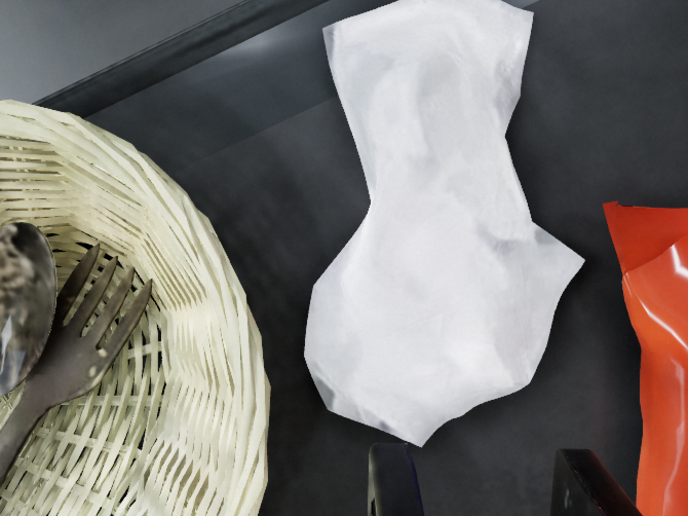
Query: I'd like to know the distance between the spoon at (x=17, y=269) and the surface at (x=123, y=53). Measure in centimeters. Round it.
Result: 86 centimetres
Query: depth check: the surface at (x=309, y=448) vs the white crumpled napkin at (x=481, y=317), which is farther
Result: the surface at (x=309, y=448)
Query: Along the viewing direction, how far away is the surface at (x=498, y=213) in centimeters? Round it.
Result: 24 centimetres
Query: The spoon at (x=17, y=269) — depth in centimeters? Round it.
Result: 25 centimetres
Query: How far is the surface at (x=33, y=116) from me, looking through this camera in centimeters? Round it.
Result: 21 centimetres
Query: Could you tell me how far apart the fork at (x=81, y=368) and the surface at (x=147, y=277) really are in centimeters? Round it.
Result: 3 centimetres
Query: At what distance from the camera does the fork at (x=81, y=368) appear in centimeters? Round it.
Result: 26 centimetres
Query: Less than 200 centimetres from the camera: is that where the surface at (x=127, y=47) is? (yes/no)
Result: yes
